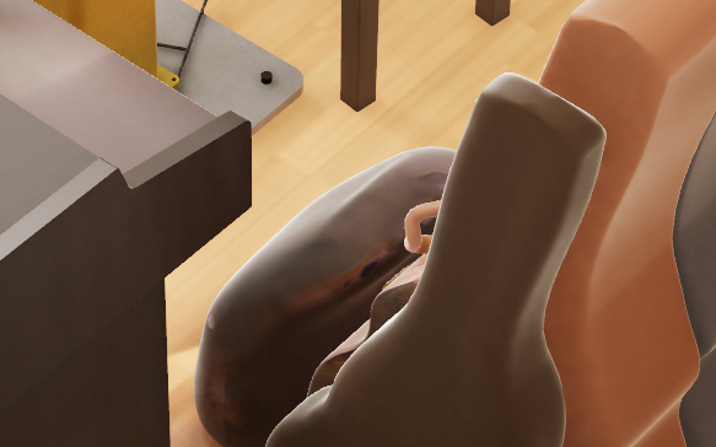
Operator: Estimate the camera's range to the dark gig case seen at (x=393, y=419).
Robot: Seen from the camera, the dark gig case seen at (x=393, y=419) lies at a depth of 12.9 feet.
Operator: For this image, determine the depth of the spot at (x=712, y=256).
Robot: The distance from the camera to the spot at (x=712, y=256) is 13.2 feet.
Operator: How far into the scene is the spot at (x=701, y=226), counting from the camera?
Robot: The camera depth at the spot at (x=701, y=226) is 13.1 feet.
